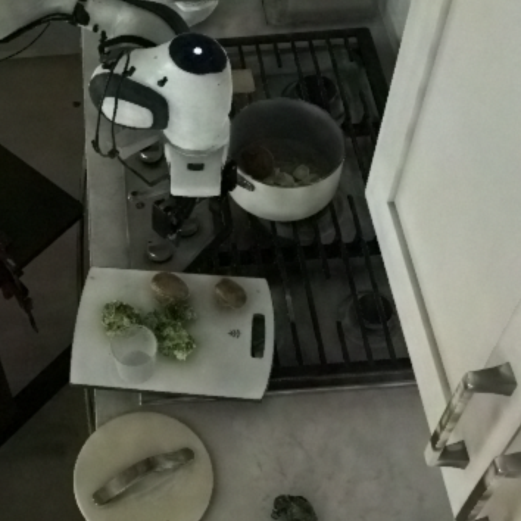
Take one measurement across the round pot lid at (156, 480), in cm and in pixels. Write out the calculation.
True size ~ 20.0 cm
Opposite edges: (73, 480), (213, 480)
Size in pixels = 213 - 73 = 140 px
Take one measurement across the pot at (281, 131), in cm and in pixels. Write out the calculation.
True size ~ 21.9 cm
Opposite edges: (286, 97), (286, 220)
Size in pixels = 220 - 97 = 123 px
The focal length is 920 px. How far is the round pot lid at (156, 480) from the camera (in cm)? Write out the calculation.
Depth = focal length * true size / size in pixels = 920 * 20.0 / 140 = 131.4 cm
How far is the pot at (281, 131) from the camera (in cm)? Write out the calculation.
Depth = focal length * true size / size in pixels = 920 * 21.9 / 123 = 163.8 cm
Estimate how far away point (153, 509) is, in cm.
129.5
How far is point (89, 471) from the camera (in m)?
1.334
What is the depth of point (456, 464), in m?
0.725
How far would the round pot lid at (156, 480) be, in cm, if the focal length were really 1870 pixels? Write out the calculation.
Depth = focal length * true size / size in pixels = 1870 * 20.0 / 140 = 267.1 cm
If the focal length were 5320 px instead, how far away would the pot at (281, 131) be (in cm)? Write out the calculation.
Depth = focal length * true size / size in pixels = 5320 * 21.9 / 123 = 947.2 cm
